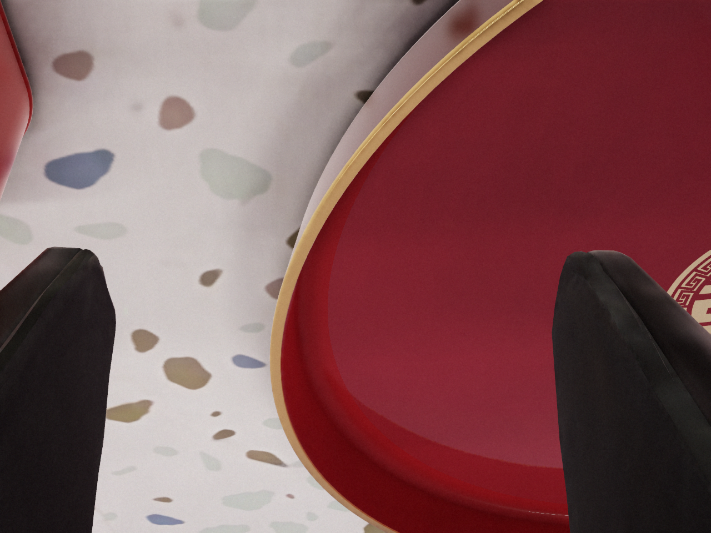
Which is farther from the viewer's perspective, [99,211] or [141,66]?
[99,211]

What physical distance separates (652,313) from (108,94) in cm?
14.5

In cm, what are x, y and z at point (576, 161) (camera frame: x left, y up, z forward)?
(-5.5, 2.6, 20.5)

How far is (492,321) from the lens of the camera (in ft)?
0.820

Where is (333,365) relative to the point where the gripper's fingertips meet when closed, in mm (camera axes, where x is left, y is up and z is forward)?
(5, -21, 162)

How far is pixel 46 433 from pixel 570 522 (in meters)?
0.056

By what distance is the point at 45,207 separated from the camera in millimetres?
214

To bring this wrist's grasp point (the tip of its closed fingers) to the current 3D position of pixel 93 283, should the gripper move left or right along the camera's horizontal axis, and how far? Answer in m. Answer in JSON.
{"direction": "left", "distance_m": 0.027}

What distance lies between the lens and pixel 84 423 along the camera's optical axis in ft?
0.288

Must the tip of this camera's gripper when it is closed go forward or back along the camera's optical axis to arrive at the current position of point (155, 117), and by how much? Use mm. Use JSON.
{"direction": "forward", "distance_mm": 94}

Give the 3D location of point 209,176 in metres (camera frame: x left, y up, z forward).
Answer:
(0.037, 0.023, 0.209)

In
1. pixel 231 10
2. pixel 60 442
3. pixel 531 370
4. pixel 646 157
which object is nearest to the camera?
pixel 60 442

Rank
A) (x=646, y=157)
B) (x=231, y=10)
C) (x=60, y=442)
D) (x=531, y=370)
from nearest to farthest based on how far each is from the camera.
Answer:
1. (x=60, y=442)
2. (x=231, y=10)
3. (x=646, y=157)
4. (x=531, y=370)

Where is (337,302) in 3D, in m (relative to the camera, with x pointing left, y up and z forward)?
(0.005, -0.010, 0.239)

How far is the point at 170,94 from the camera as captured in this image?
0.190 metres

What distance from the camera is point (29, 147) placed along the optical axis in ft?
0.654

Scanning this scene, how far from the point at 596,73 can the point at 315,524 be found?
24.0 centimetres

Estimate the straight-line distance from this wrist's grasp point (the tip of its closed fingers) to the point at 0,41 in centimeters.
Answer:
11.5

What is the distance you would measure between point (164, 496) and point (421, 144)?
0.659ft

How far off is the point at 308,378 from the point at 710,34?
15.0cm

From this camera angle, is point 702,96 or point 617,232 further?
point 617,232

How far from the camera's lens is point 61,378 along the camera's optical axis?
82mm

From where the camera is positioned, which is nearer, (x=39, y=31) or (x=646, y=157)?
(x=39, y=31)

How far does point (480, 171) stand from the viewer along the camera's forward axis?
20.5 cm

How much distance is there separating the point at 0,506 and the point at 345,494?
0.719 ft

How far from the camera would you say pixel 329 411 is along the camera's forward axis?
27.7cm

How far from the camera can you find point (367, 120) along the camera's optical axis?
0.573ft
